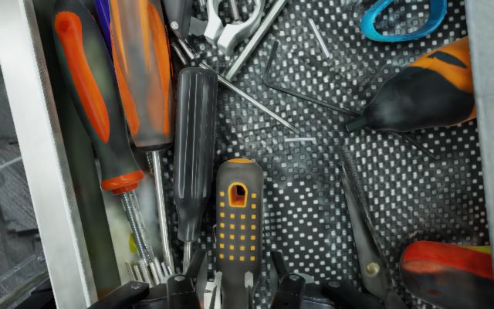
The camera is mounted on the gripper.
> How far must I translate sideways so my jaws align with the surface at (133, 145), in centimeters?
7.1cm left to line up with the surface at (133, 145).
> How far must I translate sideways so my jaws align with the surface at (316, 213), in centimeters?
5.2cm right to line up with the surface at (316, 213).
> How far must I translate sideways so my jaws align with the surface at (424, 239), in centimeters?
12.5cm right to line up with the surface at (424, 239).
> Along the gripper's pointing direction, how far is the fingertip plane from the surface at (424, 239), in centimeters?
Close to 1.1cm.
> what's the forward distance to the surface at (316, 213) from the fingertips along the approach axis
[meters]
Around 0.011m forward.
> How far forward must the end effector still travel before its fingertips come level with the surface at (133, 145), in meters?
Something like 0.015m.
